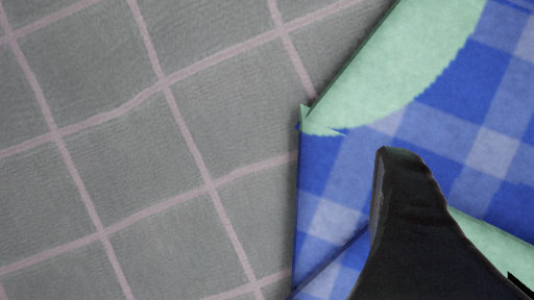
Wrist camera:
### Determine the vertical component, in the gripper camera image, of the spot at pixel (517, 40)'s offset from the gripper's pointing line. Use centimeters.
Up by 0.3 centimetres.

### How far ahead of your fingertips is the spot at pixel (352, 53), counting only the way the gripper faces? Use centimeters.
9.5 centimetres.

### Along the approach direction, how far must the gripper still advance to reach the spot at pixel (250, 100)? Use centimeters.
9.3 centimetres.

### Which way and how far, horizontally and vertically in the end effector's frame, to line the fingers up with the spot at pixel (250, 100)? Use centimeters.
Left by 5.0 centimetres; down by 2.1 centimetres.

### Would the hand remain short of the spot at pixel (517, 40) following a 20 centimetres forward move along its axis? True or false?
False.

